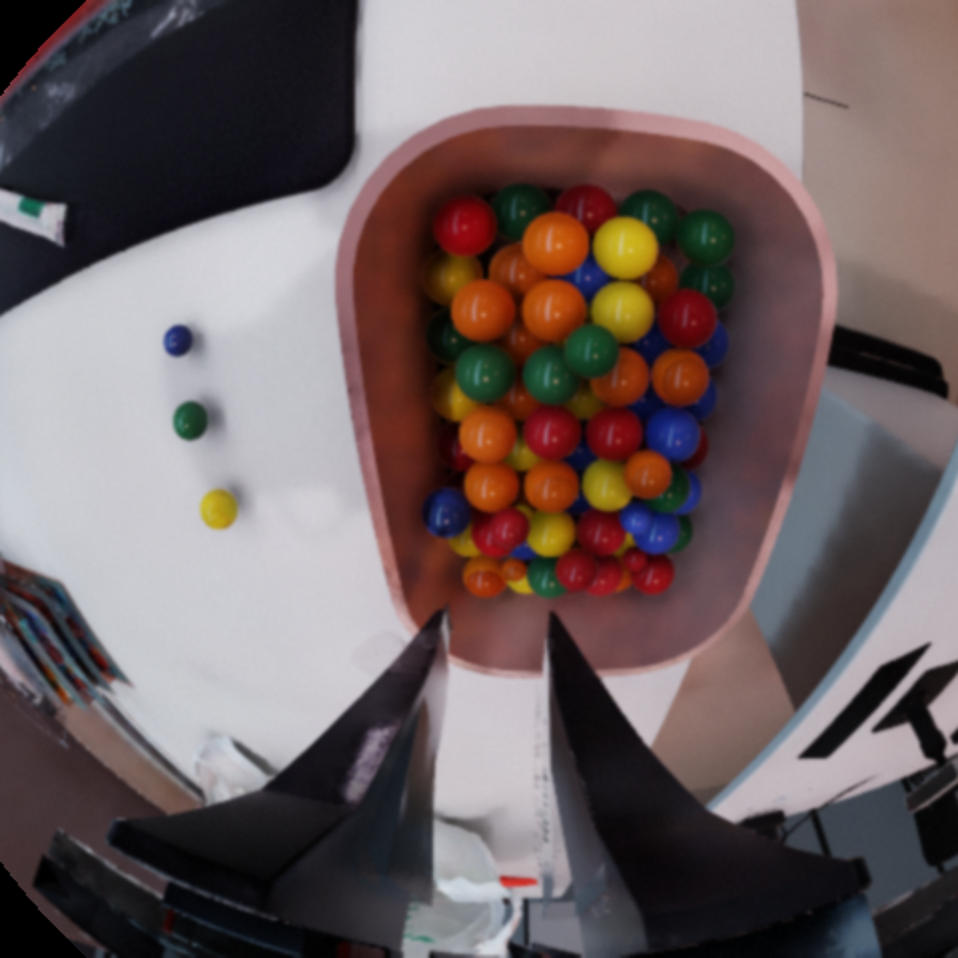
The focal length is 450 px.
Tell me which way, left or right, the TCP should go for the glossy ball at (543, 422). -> Right.
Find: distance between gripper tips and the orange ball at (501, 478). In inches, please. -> 1.9 in.
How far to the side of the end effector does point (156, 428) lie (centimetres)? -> 16.2 cm to the left.
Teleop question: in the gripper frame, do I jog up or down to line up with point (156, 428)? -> Up.
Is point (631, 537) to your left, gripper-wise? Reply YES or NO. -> NO.
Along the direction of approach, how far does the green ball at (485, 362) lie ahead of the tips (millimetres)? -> 43 mm.
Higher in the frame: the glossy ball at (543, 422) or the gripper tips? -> The glossy ball at (543, 422).
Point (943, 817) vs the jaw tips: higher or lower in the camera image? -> Lower.
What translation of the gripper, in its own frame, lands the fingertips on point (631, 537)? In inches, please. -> 1.8 in to the right, 0.5 in down, 2.2 in forward.
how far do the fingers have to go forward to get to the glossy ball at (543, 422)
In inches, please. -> 1.7 in.
